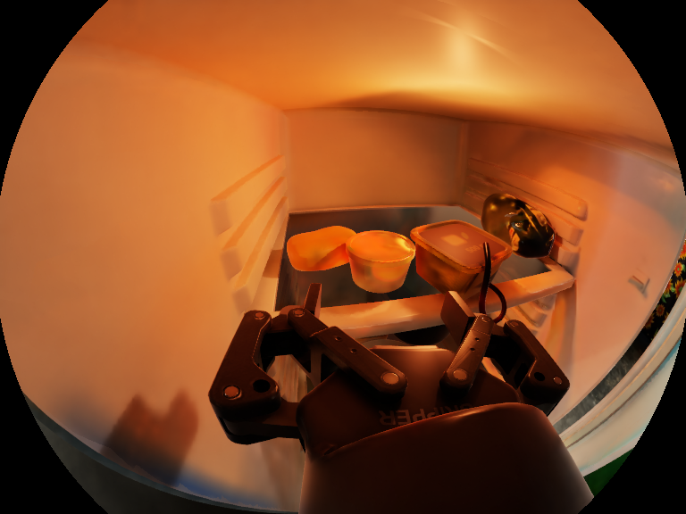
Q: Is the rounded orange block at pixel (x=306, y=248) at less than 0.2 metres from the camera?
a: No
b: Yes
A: a
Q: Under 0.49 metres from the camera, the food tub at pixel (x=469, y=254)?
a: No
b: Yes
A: b
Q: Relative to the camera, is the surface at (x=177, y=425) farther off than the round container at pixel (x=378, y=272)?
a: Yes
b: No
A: b
